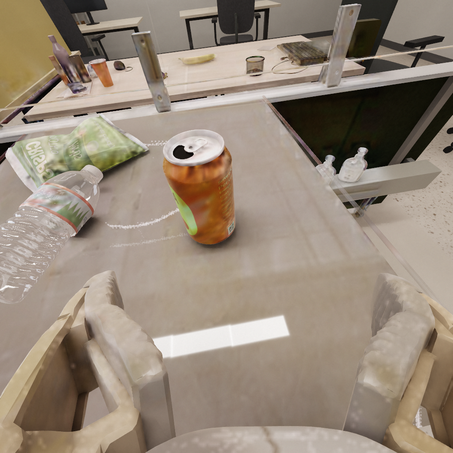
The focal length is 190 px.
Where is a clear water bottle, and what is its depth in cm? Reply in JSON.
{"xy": [71, 200], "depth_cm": 24.9}
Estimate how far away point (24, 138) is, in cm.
47.5
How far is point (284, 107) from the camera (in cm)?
70.3
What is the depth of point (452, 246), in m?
1.139
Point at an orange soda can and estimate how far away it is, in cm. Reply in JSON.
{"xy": [190, 160], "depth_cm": 16.3}
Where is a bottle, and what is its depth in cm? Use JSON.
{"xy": [358, 166], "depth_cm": 82.2}
